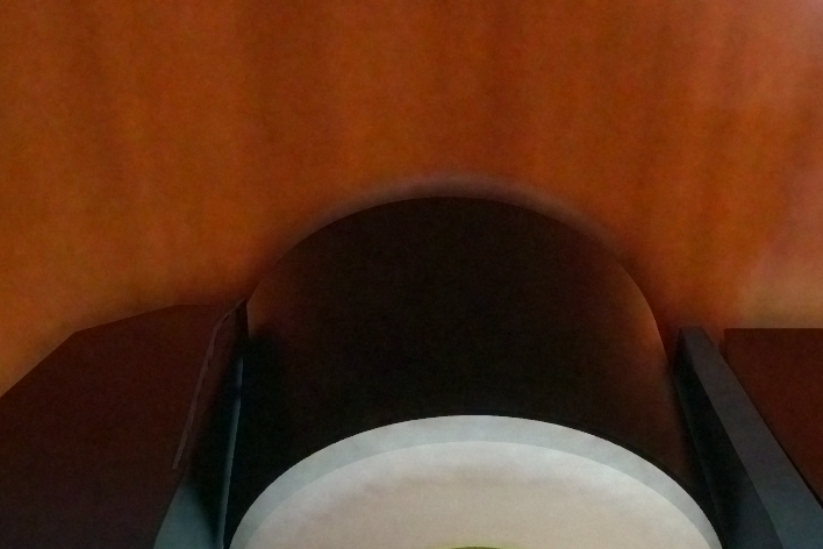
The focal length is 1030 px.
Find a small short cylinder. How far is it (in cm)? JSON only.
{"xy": [495, 441], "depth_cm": 6.1}
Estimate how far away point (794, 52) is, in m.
0.077
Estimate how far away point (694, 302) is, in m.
0.089
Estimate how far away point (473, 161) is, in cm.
8.2
